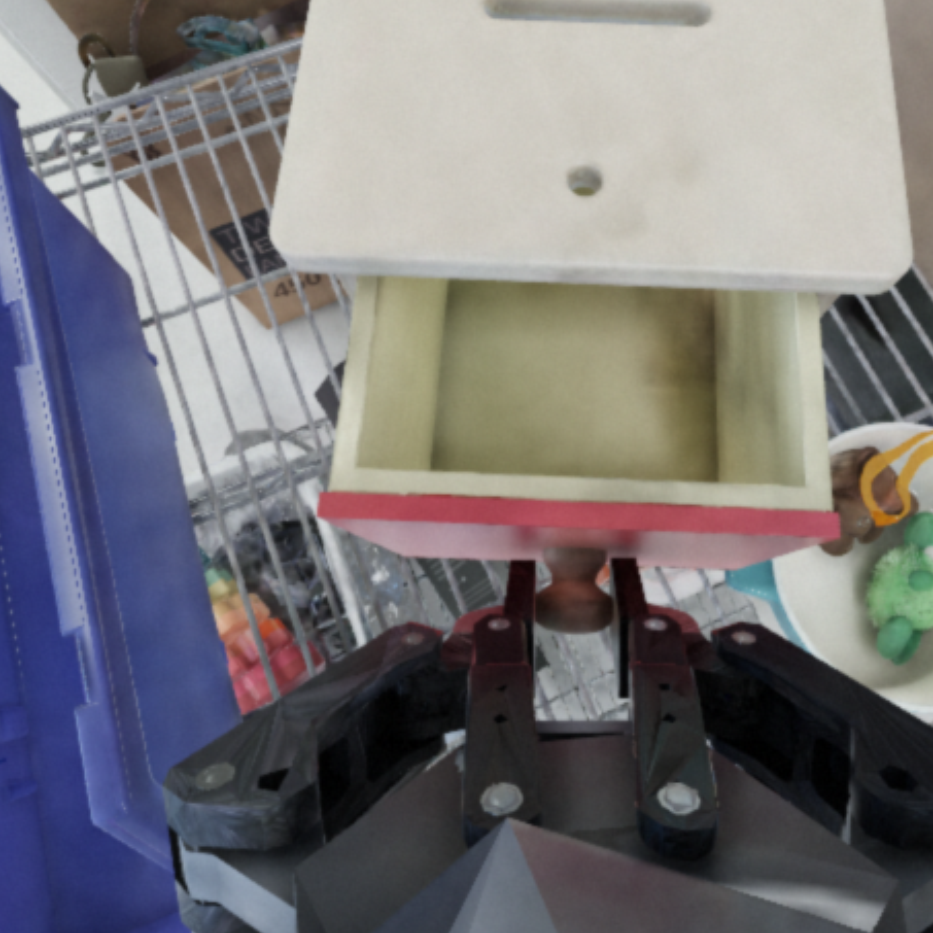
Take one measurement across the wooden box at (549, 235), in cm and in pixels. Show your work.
Actual size ≈ 14.9 cm
Edges: (270, 235), (909, 235)
Apparent size = 909 − 270 = 639 px
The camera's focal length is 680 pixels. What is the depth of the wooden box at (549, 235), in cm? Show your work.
Depth = focal length × actual size / apparent size = 680 × 14.9 / 639 = 15.9 cm
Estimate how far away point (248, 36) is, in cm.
91.4
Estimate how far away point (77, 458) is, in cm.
23.9
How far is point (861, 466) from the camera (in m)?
0.340
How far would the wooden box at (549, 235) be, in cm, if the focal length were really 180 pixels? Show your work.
Depth = focal length × actual size / apparent size = 180 × 14.9 / 639 = 4.2 cm
